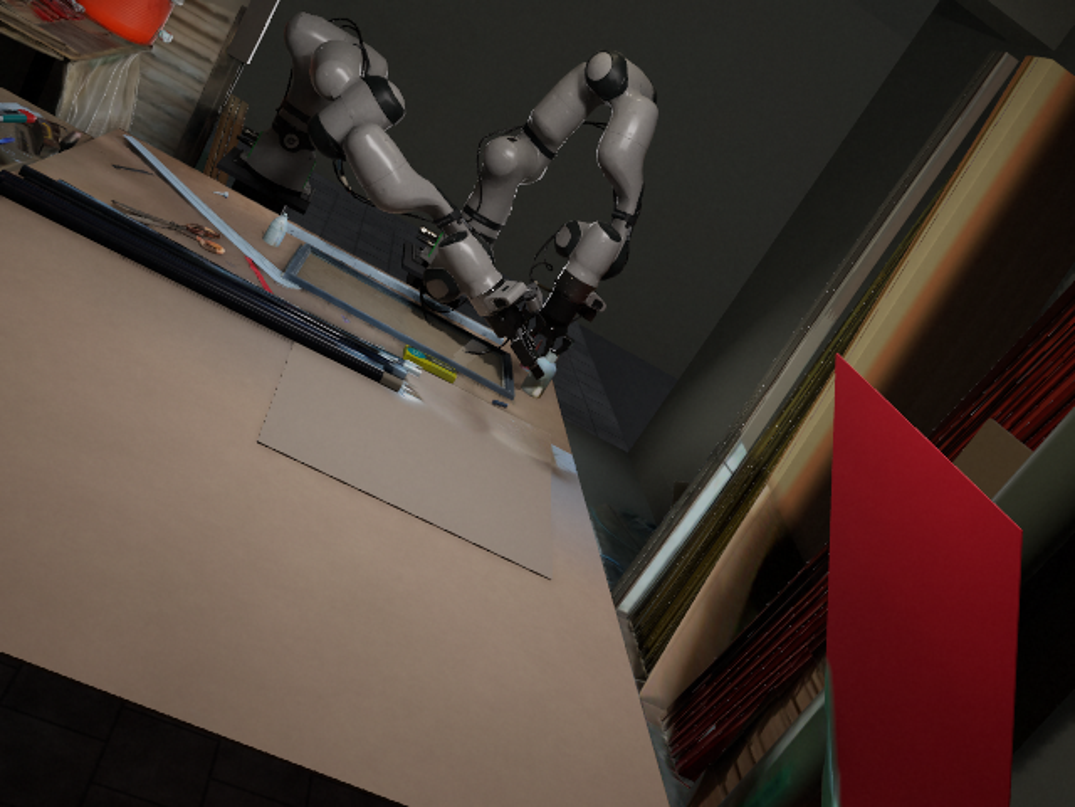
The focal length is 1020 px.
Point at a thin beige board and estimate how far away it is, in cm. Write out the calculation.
Pixel: (388, 432)
Endpoints: (280, 378), (550, 505)
Apparent size = √((550 − 280)² + (505 − 378)²) = 298 px
True size ≈ 50.7 cm
Distance from the camera = focal length × true size / apparent size = 1020 × 50.7 / 298 = 173.5 cm
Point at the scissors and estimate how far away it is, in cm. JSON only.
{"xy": [160, 222], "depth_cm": 189.6}
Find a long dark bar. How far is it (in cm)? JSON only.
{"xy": [115, 244], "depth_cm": 167.5}
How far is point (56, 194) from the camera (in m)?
1.708
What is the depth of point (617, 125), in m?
2.335
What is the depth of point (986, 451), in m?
2.248
